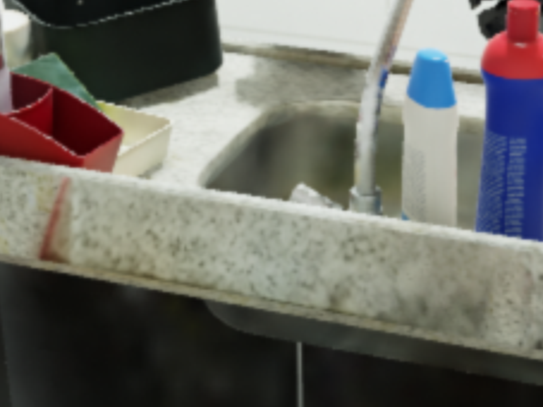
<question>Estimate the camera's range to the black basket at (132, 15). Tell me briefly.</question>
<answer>Roughly 1.55 meters from the viewpoint.</answer>
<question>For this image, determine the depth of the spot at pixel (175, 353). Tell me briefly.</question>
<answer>Maybe 1.91 meters.</answer>
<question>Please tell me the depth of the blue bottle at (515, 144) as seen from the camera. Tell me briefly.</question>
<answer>Around 1.17 meters.</answer>
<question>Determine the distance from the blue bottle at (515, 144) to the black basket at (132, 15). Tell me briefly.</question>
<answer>I get 0.53 meters.</answer>
